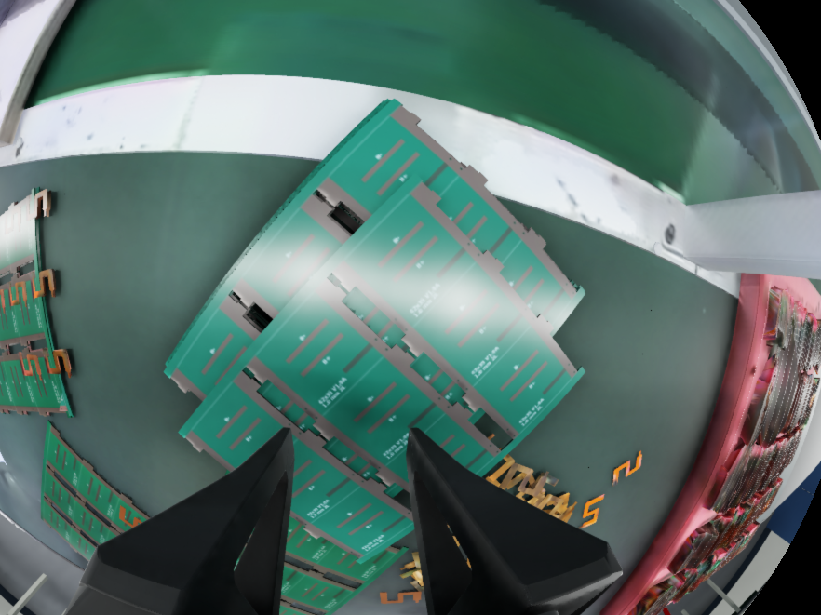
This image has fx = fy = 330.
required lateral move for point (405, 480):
Right
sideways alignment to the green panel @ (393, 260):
Right 1.7 centimeters
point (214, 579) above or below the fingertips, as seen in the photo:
Below
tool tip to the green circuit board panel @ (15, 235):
24.8 centimeters
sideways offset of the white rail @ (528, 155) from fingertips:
Right 8.7 centimeters
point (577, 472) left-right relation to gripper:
Right
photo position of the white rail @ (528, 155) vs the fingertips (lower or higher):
Higher
